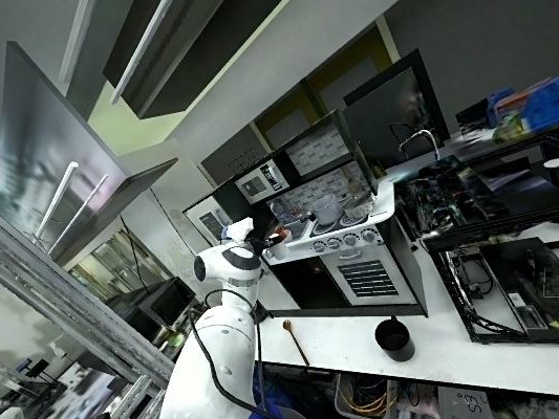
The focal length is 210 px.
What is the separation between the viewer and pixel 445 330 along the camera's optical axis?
803 millimetres

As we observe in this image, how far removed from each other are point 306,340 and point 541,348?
2.808 ft

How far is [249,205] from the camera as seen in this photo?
3.742 feet

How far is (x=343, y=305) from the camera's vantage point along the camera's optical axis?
42.18 inches

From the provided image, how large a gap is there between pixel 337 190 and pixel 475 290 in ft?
2.198

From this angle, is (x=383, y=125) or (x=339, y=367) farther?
(x=383, y=125)

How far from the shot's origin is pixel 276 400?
10.38 inches

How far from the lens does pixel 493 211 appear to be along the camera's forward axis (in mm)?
517

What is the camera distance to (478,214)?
633mm

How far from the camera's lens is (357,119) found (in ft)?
3.556

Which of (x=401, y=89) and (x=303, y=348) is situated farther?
(x=303, y=348)

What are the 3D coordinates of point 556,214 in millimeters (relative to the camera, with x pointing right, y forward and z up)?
(607, 456, -10)

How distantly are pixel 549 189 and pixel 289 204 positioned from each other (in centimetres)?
91.8

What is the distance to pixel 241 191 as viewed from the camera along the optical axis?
1.121m

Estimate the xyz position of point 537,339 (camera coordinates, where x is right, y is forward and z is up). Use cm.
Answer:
(77.5, 62.5, -39.1)

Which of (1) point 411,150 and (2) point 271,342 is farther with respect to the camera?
(2) point 271,342

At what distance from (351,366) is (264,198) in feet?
2.778
